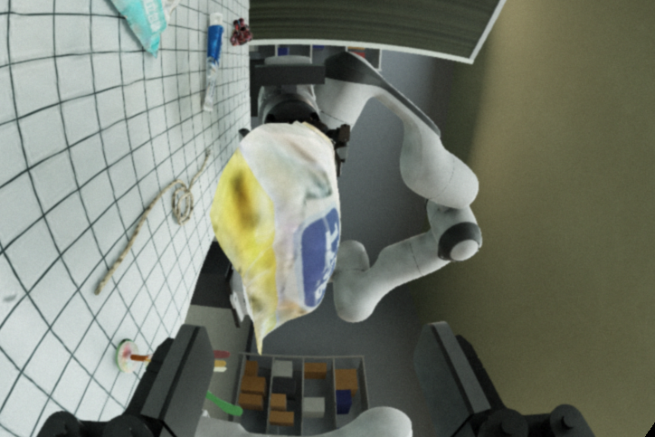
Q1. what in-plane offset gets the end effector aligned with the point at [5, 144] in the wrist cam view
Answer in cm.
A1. left 20.6 cm; up 7.0 cm

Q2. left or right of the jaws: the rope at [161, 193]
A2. left

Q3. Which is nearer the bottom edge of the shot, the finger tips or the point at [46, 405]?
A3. the point at [46, 405]

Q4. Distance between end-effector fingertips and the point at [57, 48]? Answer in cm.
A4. 27.1 cm

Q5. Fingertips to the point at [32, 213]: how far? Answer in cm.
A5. 21.8 cm

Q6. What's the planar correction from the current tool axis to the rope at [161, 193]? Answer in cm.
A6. left 19.9 cm; down 3.9 cm

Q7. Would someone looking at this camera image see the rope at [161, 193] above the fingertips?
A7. yes

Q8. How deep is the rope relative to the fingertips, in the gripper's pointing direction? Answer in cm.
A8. 26.8 cm

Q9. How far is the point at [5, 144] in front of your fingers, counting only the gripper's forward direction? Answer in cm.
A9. 5.4 cm

